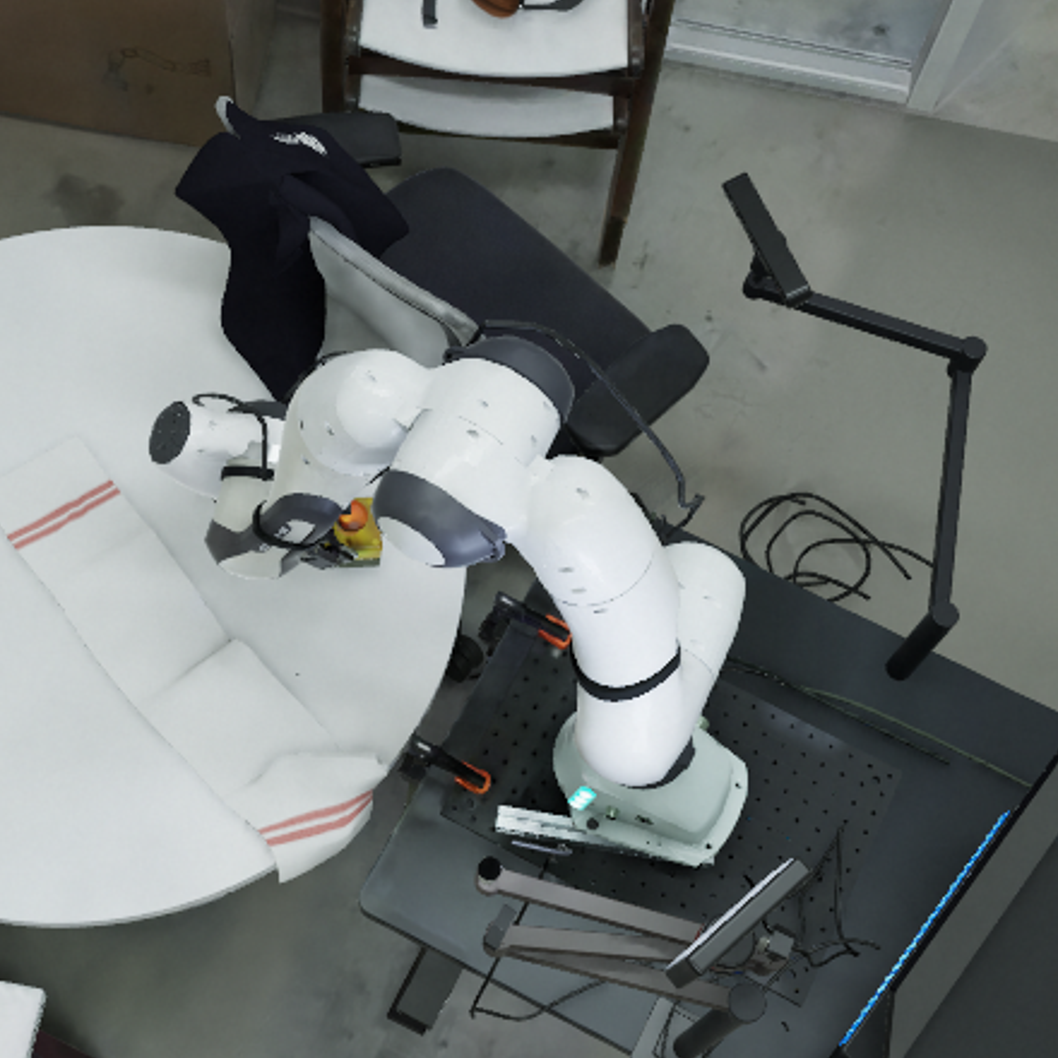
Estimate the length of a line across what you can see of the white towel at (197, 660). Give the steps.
Physical size ≈ 61.7 cm
Endpoints: (31, 461), (348, 841)
Apparent size = sqrt((348 - 31)^2 + (841 - 461)^2) = 495 px
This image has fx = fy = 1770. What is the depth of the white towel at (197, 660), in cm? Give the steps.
Distance = focal length * physical size / apparent size = 1770 * 61.7 / 495 = 220.6 cm
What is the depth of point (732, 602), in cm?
172.5
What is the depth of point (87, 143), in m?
3.28
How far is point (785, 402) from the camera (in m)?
3.17
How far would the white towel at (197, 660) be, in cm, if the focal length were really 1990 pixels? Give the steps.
Distance = focal length * physical size / apparent size = 1990 * 61.7 / 495 = 248.0 cm
